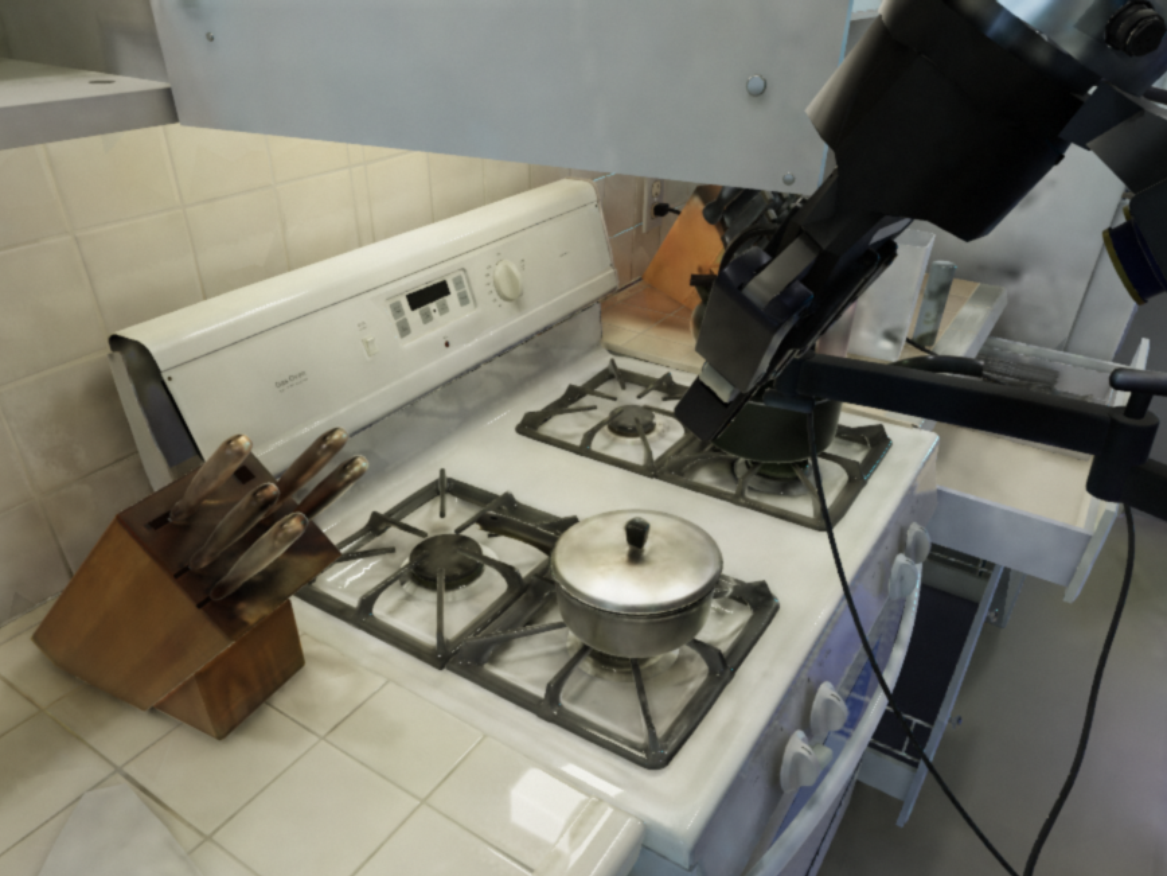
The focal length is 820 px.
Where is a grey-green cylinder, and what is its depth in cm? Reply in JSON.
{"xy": [935, 283], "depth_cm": 132.4}
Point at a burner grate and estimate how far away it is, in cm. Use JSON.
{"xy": [586, 728], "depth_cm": 69.6}
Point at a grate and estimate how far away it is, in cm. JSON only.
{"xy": [354, 614], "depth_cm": 81.6}
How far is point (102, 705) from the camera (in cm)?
70.7
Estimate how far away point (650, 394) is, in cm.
128.1
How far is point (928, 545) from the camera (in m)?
1.022
